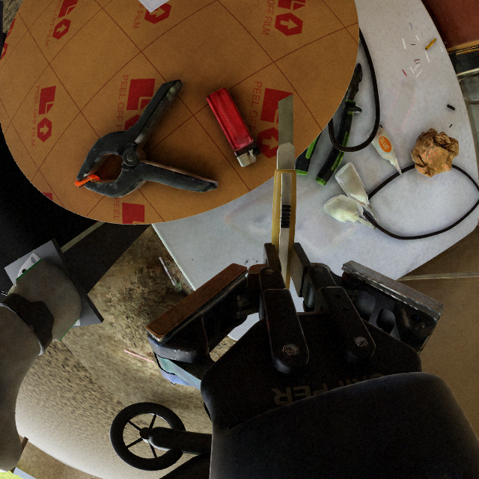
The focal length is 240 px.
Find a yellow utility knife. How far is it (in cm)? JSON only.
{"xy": [289, 194], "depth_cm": 14.5}
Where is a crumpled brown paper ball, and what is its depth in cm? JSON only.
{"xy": [427, 156], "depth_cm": 24.8}
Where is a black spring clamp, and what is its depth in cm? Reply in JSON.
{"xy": [136, 174], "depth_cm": 20.5}
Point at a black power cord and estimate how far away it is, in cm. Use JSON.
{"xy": [361, 35], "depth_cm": 21.7}
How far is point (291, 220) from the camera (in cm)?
15.1
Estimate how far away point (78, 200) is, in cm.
23.9
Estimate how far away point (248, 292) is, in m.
0.117
